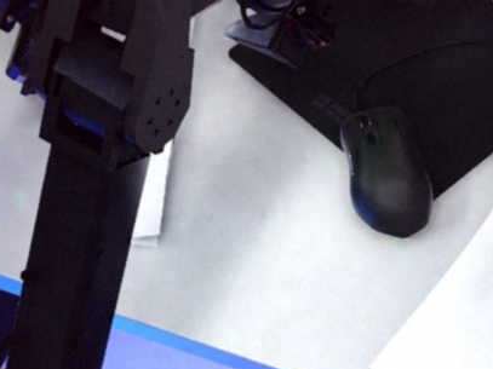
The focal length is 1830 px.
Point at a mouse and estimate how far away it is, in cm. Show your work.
Pixel: (393, 150)
Edges: (363, 111), (405, 238)
Size in pixels = sqrt((405 - 363)**2 + (238 - 111)**2) = 134 px
True size ~ 11.5 cm
Distance from the camera = focal length * true size / size in pixels = 1830 * 11.5 / 134 = 157.1 cm
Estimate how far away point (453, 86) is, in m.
1.582
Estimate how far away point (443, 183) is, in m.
1.524
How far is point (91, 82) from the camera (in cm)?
112.7
